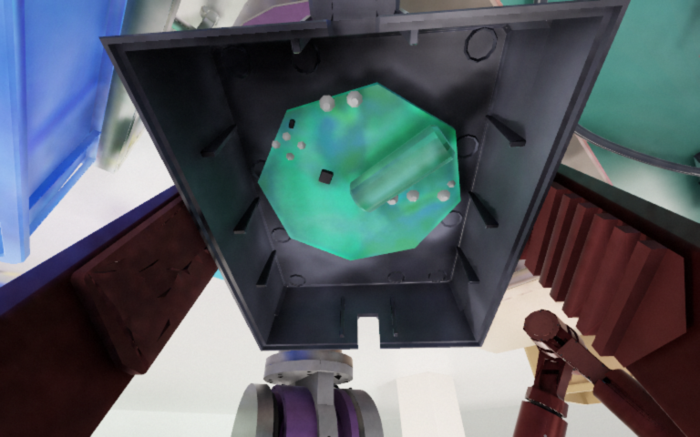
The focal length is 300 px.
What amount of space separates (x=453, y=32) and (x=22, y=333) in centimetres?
8.2

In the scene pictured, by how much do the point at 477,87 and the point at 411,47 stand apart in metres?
0.02

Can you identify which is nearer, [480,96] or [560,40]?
[560,40]

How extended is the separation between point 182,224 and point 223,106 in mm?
29

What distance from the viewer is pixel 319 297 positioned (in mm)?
109

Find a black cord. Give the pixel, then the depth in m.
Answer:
(621,151), 0.200 m

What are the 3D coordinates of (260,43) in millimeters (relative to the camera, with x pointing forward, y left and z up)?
(62, 19, 37)

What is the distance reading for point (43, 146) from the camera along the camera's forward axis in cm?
27.7

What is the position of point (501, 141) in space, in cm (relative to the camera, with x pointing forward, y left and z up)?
(6.8, -3.5, 1.8)

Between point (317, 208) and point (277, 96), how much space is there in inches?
1.24

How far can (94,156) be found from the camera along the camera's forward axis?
41.0 centimetres

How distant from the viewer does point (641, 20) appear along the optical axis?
154 mm

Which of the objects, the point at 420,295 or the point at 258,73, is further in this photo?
the point at 420,295

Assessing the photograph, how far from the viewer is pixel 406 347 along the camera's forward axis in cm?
9.6

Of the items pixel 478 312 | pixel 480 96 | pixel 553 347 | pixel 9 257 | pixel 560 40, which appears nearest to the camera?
pixel 560 40

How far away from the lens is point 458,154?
0.08 m

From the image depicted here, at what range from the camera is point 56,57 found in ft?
0.75

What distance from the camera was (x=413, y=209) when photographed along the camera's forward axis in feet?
0.28
